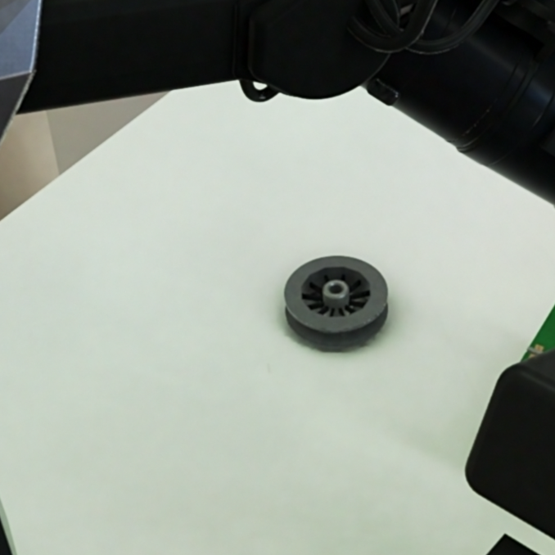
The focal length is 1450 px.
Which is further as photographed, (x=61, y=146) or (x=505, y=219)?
(x=61, y=146)

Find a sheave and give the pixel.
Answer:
(302, 322)

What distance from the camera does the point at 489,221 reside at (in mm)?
1022

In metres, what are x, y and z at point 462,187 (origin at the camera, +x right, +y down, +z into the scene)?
(0.134, -0.065, 1.048)

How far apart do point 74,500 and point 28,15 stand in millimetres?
454

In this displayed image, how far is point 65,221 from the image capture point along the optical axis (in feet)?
3.429

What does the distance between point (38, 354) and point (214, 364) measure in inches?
4.59

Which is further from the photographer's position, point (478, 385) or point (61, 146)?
point (61, 146)

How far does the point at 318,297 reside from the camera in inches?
37.73

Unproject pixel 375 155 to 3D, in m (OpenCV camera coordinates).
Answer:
(0.073, -0.090, 1.078)

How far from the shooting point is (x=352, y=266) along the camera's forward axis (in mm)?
967

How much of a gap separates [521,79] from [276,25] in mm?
114

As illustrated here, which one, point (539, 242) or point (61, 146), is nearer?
point (539, 242)

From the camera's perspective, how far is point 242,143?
109.6 cm

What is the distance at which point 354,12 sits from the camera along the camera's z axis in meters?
0.504

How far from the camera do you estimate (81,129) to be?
1.642 meters

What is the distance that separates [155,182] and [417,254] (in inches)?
8.06

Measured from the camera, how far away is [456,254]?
100.1cm
